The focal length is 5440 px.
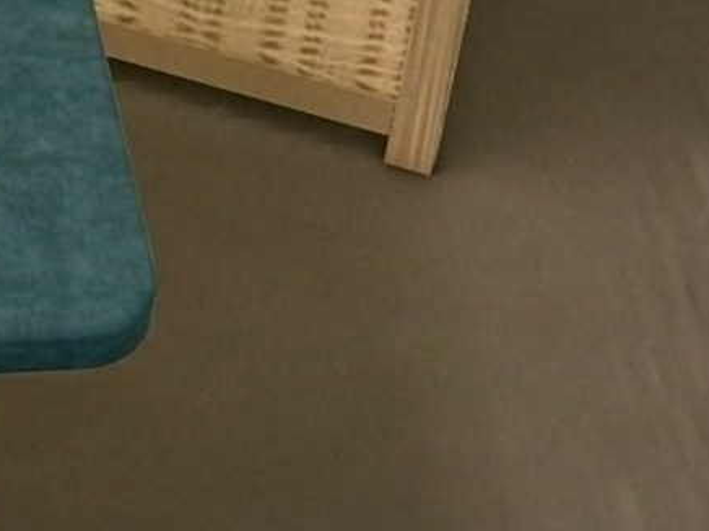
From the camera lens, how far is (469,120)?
3.750 metres

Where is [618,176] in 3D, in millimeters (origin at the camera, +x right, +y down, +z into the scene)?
(180, -61, 3728)

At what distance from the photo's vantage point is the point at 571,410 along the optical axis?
11.699 feet

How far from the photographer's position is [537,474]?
11.552 ft

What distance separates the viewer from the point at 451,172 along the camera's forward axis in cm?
371.2

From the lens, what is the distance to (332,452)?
3514 mm

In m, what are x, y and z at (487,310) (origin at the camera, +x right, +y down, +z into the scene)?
(0.088, 0.030, 3.622)

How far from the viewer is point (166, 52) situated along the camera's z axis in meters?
3.700

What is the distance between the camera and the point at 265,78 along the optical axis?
3690mm

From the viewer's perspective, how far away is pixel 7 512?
3.445 metres

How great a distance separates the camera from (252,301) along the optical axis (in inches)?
141.86
